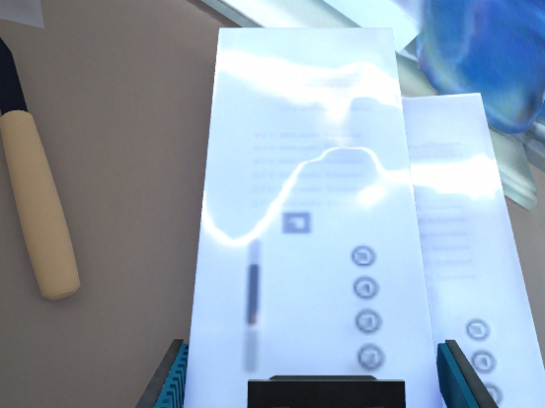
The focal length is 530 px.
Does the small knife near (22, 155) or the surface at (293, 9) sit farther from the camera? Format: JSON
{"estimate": "surface at (293, 9)"}
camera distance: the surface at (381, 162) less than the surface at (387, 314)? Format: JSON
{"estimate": false}
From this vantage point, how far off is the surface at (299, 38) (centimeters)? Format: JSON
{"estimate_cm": 26.7}
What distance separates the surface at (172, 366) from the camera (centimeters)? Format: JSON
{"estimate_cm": 18.3}
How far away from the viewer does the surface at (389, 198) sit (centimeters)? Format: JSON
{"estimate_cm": 21.8}
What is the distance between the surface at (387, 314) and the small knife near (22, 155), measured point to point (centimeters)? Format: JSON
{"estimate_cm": 15.1}
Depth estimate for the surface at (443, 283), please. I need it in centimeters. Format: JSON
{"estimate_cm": 22.8}
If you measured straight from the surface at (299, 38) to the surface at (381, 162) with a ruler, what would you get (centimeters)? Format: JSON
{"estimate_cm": 8.3}
